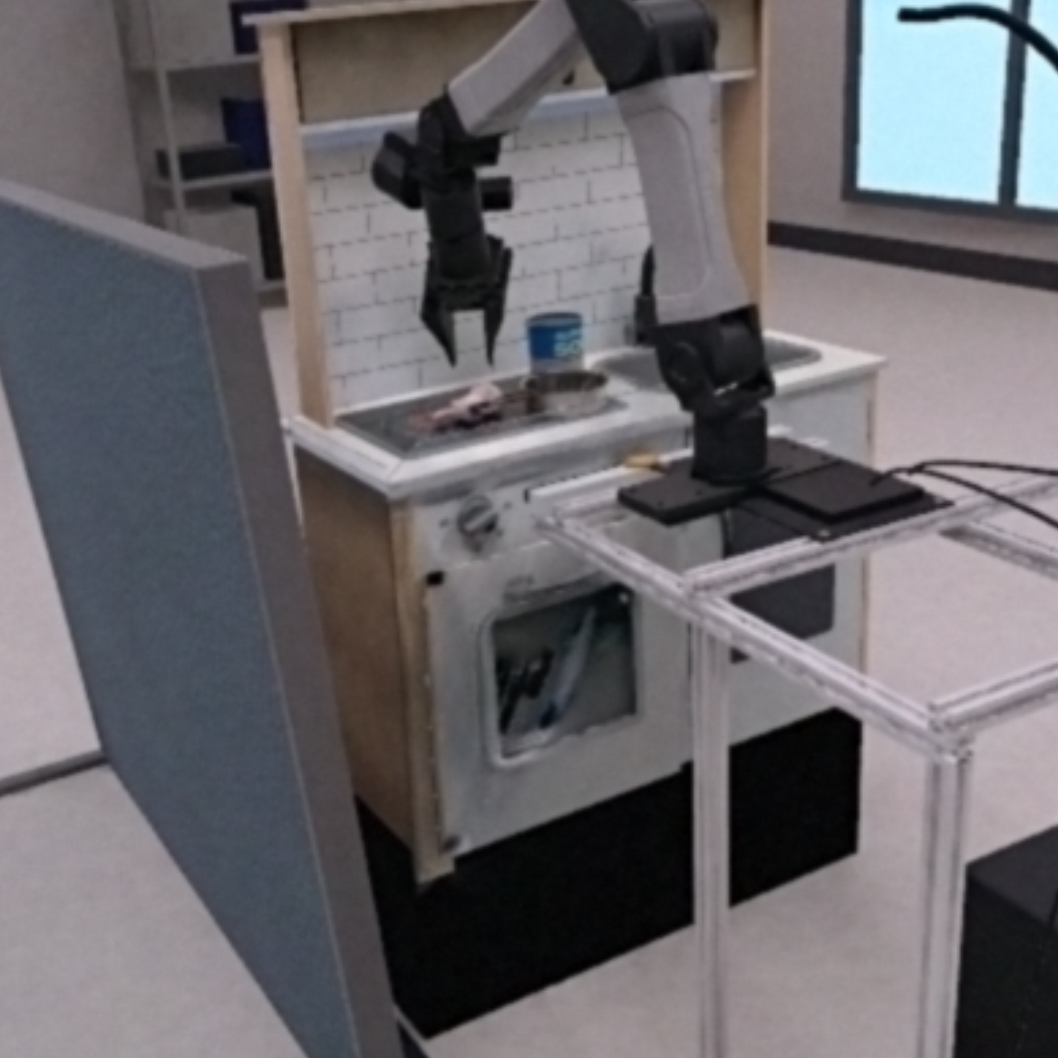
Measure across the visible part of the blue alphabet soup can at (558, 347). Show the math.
Physical span ≈ 6.3 cm
Edges: (527, 351), (583, 345)
Apparent span = sqrt((583 - 527)^2 + (351 - 345)^2) = 56 px
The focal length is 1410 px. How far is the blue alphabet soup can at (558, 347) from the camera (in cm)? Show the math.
Depth = focal length * physical span / apparent span = 1410 * 6.3 / 56 = 158.6 cm
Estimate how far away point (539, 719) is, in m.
1.560
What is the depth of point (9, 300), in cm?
180.3
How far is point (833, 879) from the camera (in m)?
1.846
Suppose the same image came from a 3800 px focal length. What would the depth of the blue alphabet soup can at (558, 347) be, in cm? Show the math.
Depth = focal length * physical span / apparent span = 3800 * 6.3 / 56 = 427.5 cm
